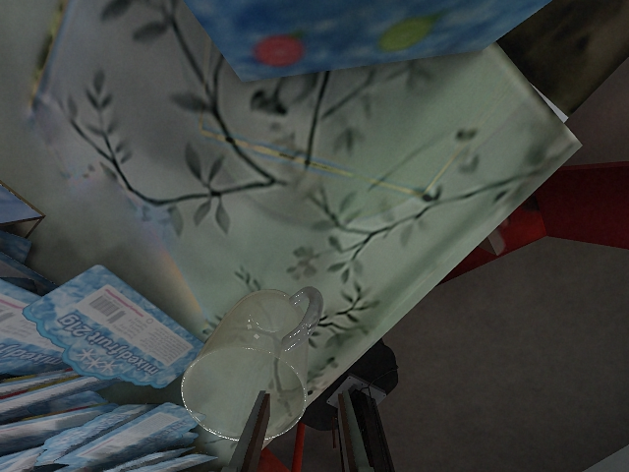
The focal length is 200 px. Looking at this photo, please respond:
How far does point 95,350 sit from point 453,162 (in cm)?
37.9

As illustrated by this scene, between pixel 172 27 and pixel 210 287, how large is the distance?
231mm

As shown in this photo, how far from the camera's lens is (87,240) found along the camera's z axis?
0.676 ft

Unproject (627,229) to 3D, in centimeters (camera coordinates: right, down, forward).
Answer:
(56.5, -1.2, 36.1)

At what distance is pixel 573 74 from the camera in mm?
173

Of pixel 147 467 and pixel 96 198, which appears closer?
pixel 96 198

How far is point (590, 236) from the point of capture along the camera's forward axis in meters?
0.414

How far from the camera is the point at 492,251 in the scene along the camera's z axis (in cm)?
44.2

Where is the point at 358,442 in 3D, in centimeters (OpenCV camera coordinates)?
(2.1, 9.9, 9.6)

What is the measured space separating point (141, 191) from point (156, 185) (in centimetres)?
1.7

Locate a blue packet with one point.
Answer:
(129, 326)

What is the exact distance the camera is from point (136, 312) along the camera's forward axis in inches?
7.72

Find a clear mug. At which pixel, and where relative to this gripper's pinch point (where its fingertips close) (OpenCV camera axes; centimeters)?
(257, 359), offset (-5.2, 2.0, 7.9)

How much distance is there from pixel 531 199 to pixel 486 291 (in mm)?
806

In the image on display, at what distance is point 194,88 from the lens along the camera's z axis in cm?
17.0

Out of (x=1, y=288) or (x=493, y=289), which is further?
(x=493, y=289)

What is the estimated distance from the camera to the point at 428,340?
113.9cm

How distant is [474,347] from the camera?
1151 millimetres

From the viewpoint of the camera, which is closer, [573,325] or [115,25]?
[115,25]
